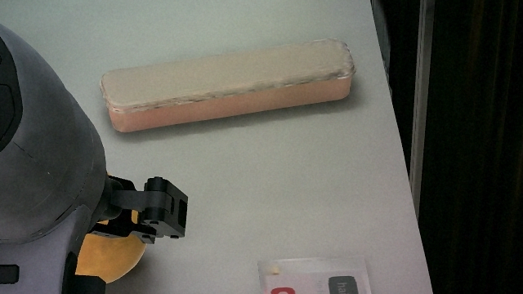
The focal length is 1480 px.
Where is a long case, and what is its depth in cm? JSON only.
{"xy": [260, 104], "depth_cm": 111.9}
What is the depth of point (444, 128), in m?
1.364
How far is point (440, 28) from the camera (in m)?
1.338
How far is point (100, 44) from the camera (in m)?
1.201
